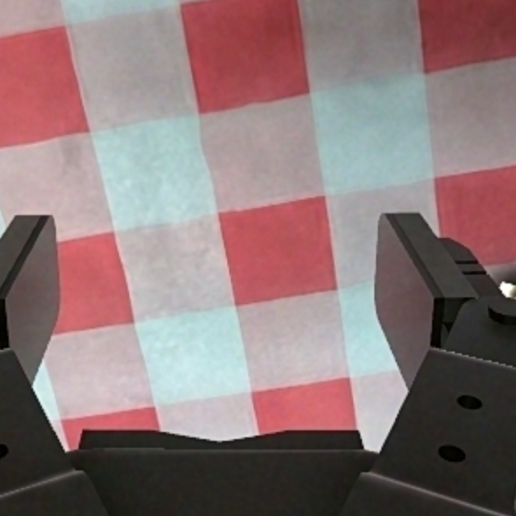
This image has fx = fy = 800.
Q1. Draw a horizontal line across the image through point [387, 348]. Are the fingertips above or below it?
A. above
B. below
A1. A

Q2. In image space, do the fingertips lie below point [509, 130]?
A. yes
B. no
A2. A

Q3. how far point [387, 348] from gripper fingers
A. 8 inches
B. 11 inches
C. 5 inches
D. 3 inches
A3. A

